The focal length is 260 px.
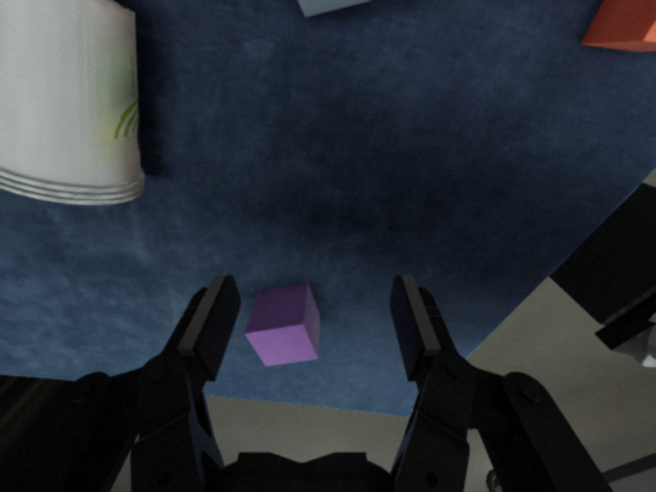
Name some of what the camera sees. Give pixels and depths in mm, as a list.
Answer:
- paper cup (2,178): 117 mm
- purple cube (280,328): 207 mm

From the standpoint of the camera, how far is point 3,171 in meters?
0.116

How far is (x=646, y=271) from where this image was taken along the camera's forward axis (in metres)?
0.267

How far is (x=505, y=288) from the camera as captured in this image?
0.836 feet

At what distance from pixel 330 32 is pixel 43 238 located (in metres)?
0.272

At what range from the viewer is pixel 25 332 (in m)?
0.284

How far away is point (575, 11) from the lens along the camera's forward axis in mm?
137

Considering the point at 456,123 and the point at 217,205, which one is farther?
the point at 217,205

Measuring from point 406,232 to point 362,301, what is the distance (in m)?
0.089

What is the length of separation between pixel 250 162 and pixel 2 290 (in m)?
0.285

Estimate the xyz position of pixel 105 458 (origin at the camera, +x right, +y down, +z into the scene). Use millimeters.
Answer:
(-66, 63, 76)

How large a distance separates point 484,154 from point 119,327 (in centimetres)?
38.3

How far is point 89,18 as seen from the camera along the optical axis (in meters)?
0.105

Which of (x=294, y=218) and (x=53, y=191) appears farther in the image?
(x=294, y=218)

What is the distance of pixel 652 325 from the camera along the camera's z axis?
10.21 inches

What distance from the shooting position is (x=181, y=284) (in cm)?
24.6

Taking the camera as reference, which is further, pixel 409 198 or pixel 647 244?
pixel 647 244

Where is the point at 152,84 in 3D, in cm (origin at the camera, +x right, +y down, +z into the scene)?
(-10.5, -9.6, 15.4)
